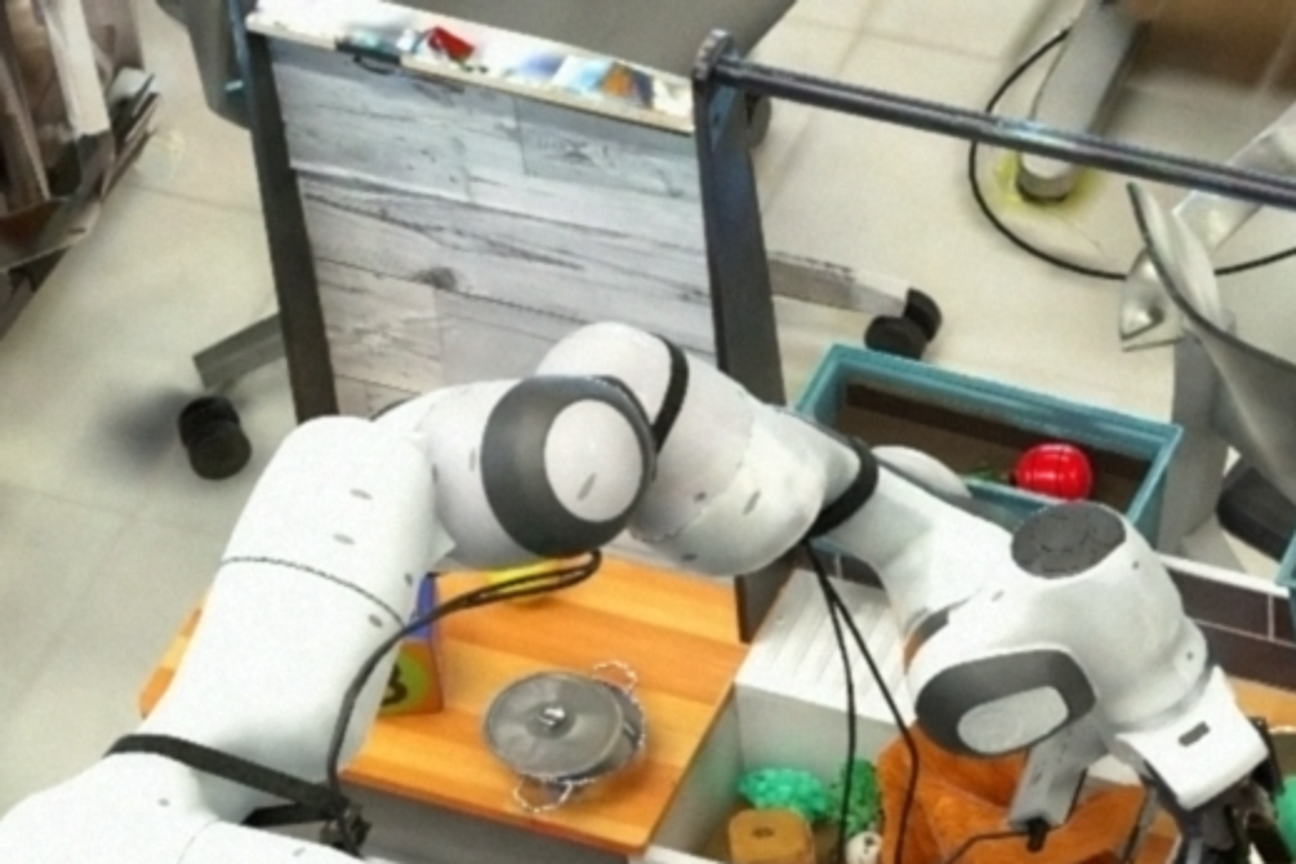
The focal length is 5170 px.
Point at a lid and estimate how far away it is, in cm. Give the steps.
Position in the image: (518, 722)
Edge pixels: (482, 724), (623, 724)
Apparent size = 623 - 482 = 141 px
True size ~ 9.8 cm
Distance = focal length * true size / apparent size = 5170 * 9.8 / 141 = 359.3 cm
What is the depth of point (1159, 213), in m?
3.668
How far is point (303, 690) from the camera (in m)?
2.840
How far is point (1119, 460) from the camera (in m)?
3.568
